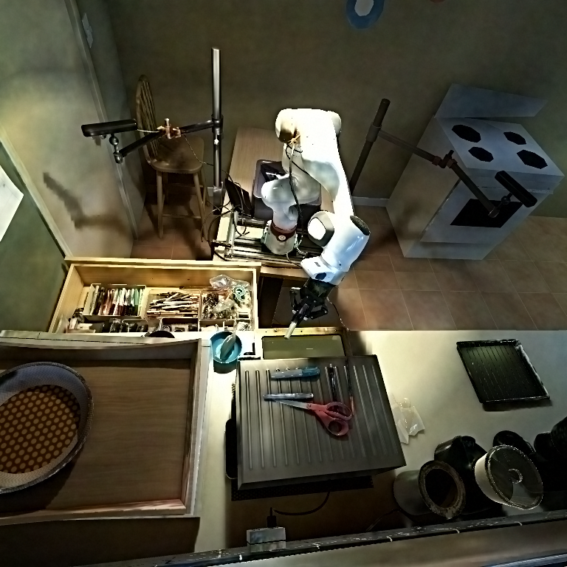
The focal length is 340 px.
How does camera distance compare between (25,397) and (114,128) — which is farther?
(114,128)

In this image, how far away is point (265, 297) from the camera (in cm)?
187.2

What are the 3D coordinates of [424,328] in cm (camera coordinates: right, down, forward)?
(105.2, 34.0, 254.4)

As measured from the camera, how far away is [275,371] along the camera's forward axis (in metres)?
0.945

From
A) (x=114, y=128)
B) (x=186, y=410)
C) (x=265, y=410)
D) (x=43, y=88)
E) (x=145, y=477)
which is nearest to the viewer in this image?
(x=145, y=477)

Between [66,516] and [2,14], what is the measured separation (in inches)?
54.58

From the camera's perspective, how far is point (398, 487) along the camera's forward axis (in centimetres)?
102.2

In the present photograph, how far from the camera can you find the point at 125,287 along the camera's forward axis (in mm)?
1497

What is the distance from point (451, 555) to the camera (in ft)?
2.286

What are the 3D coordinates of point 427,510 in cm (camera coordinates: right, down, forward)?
(39.5, 62.1, 93.0)

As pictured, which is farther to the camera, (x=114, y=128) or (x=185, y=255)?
(x=185, y=255)

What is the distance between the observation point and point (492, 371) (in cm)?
130.7

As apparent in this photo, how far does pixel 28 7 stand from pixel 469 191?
246.8 cm

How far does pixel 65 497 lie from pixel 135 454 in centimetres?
13.9

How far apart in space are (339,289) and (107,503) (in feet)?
7.056

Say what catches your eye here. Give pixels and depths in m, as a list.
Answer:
- wooden chair (177,152): 2.254 m

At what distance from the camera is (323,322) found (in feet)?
8.014

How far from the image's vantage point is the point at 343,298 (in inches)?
101.96
